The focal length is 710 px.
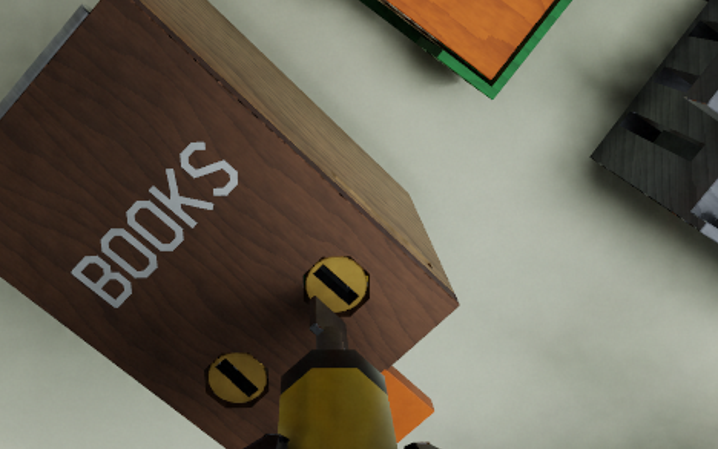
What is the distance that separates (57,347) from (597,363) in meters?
0.227

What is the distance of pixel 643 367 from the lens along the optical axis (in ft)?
1.024

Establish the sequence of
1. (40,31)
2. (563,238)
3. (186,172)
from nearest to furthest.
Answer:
(186,172), (40,31), (563,238)

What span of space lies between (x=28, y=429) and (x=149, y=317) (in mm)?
163

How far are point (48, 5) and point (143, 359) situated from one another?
0.137 meters

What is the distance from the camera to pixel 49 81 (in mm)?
160

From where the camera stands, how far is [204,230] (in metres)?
0.175

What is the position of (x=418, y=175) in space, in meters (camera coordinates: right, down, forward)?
(0.022, -0.019, 0.275)

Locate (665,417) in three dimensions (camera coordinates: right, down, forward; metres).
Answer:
(0.133, 0.084, 0.322)

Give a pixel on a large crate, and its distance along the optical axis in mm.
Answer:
(128, 219), 172 mm

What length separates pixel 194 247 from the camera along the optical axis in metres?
0.176

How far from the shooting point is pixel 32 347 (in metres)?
0.289

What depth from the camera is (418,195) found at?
10.95 inches

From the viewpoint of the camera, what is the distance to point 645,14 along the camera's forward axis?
261 millimetres

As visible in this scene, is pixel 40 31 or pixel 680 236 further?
pixel 680 236

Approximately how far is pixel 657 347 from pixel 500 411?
0.071 meters

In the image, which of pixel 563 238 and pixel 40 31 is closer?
pixel 40 31

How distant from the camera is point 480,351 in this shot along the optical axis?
0.998 ft
